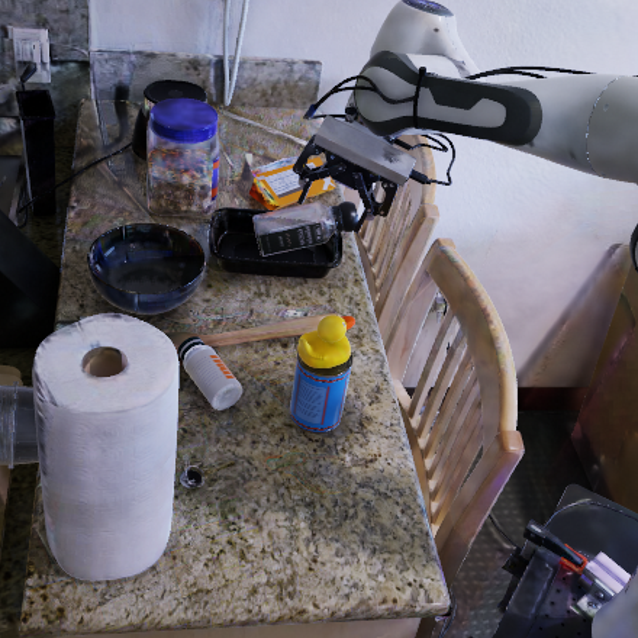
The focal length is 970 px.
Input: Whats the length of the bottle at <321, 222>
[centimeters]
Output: 13
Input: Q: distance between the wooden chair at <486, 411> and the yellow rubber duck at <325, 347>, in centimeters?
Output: 27
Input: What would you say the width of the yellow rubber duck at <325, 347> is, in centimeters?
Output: 7
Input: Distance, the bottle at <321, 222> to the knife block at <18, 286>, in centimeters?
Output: 49
